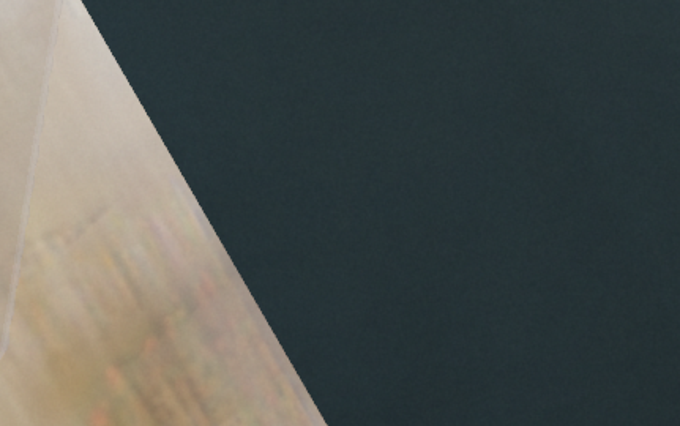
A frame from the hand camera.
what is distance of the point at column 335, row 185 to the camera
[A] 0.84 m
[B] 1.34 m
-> B
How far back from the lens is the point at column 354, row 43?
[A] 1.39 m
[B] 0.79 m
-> A
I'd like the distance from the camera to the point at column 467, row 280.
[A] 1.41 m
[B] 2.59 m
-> A
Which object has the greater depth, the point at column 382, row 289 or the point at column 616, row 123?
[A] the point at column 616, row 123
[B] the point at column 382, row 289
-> A
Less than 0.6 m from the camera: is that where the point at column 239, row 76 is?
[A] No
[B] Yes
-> A
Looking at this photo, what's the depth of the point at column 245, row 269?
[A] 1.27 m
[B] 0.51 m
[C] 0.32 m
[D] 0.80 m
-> A
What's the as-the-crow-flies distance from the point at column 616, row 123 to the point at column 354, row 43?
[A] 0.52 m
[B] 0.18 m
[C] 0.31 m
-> C
